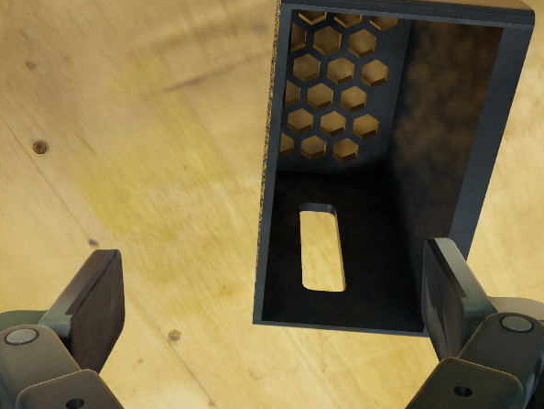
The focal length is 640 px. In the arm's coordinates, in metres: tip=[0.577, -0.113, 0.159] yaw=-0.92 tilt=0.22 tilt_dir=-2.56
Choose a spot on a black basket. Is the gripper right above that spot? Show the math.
Black basket: pixel (441, 65)
Going straight down, the gripper lands at: (273, 163)
Error right in the picture ≈ 0.068 m
Error up in the picture ≈ 0.016 m
Picture right, in the arm's axes = (cos(yaw), sin(yaw)) = (cos(-0.92), sin(-0.92)) = (0.606, -0.796)
Picture up, in the arm's axes = (-sin(yaw), cos(yaw)) = (0.796, 0.606)
Move = error right · picture right + error up · picture up = 0.068 · (0.606, -0.796) + 0.016 · (0.796, 0.606) = (0.054, -0.044) m
Goal = tip + move = (0.577, -0.113) + (0.054, -0.044) = (0.631, -0.157) m
Length of the move = √(0.054² + (-0.044)²) = 0.070 m
Lined up (within 0.02 m)? 0.070 ≥ 0.02, so no
